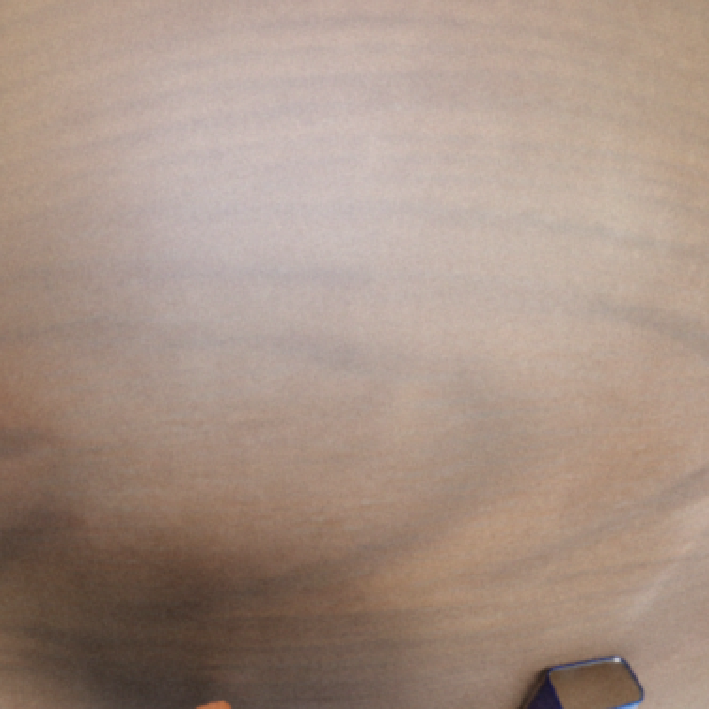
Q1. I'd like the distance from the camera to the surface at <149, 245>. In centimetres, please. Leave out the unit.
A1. 8.3

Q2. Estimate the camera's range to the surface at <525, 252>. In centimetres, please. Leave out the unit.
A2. 9.4

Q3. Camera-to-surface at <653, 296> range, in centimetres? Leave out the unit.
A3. 10.1

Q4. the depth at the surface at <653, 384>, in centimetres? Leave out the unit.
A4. 10.7

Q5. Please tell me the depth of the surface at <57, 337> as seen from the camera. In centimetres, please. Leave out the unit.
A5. 8.5

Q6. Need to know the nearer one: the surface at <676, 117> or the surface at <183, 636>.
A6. surface at <676, 117>

